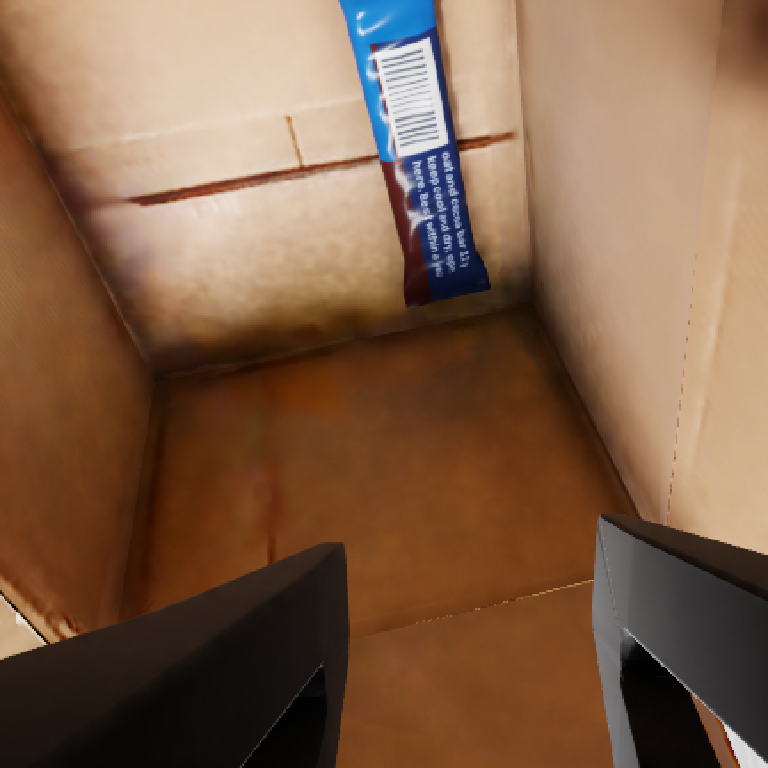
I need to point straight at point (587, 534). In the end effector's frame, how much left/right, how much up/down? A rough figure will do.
3 cm to the right, then 5 cm down
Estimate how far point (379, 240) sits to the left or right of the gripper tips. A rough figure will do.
3 cm to the left
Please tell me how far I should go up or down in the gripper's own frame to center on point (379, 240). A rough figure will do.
2 cm up
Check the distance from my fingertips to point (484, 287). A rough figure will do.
17 cm
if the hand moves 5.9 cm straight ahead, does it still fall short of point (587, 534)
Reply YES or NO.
YES
